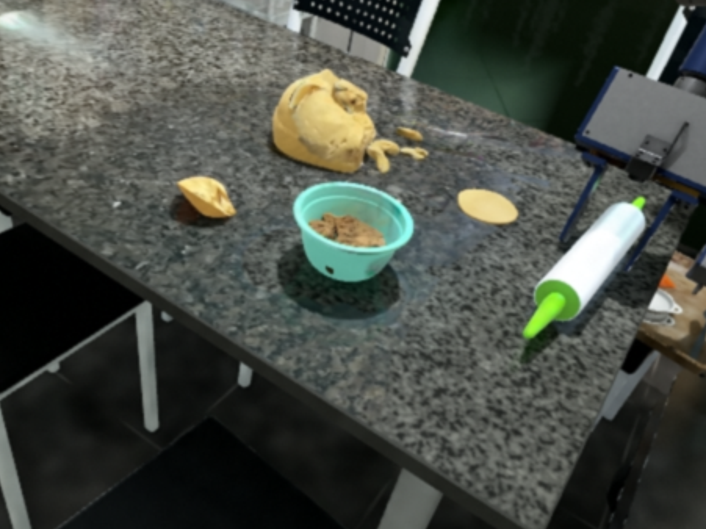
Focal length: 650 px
The scene depth at the white cylinder at [595, 249] is 0.695 metres.
From the look of it, the yellow dough disc at [489, 208] is 0.810 metres from the camera.
In this image, the depth of the teal bowl at [401, 223] is roughly 0.656 metres.
The white cylinder at [595, 249] lies at a distance from the teal bowl at [401, 223] of about 0.210 metres.
The camera's distance to pixel [686, 440] comes out to 1.041 metres.
In this image, the depth of pixel [537, 144] is roughly 0.991 metres.
